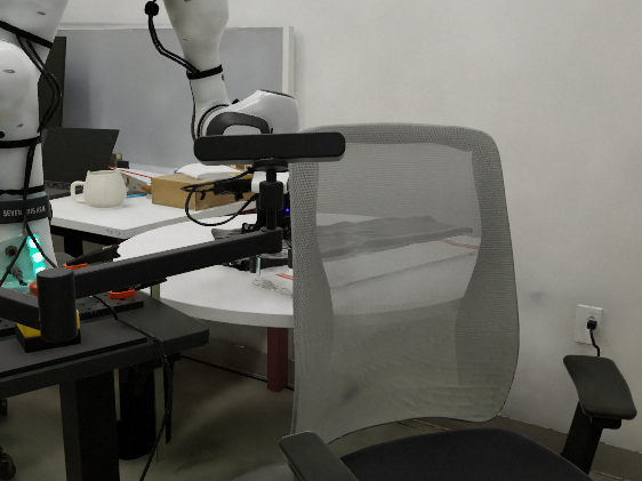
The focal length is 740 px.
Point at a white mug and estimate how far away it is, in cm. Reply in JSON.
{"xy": [106, 189], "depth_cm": 217.1}
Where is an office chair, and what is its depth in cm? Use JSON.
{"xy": [454, 341], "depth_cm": 140.4}
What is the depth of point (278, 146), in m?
0.850
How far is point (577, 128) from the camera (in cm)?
207.7
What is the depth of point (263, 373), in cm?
282.4
